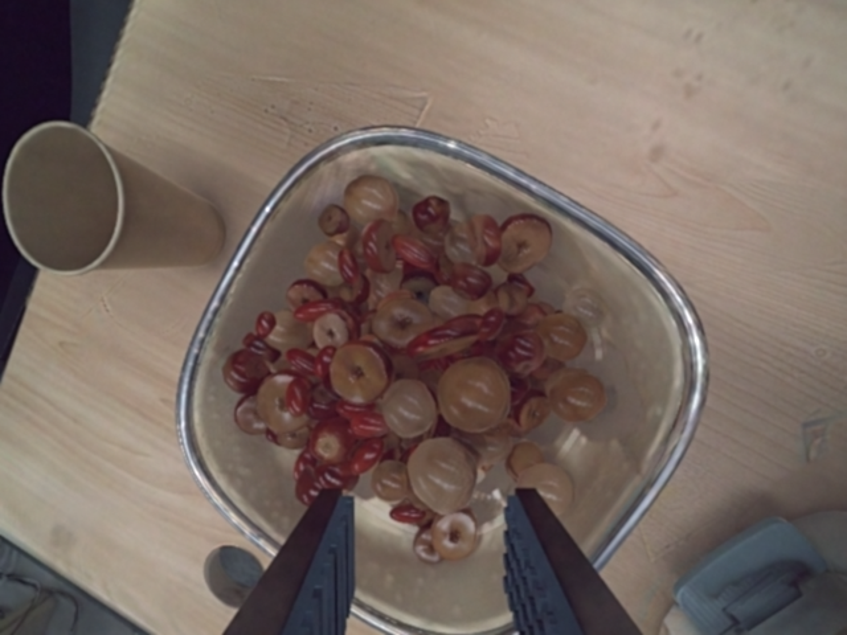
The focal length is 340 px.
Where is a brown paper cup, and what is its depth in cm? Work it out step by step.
Position in the image: (56, 176)
Edges: (72, 276), (139, 162)
Size in the image = √((139 - 72)² + (276 - 162)²) = 132 px
Real size ≈ 6.8 cm
Depth = focal length × real size / size in the image = 340 × 6.8 / 132 = 17.5 cm
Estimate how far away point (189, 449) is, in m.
0.114
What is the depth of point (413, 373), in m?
0.101
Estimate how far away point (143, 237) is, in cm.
18.3
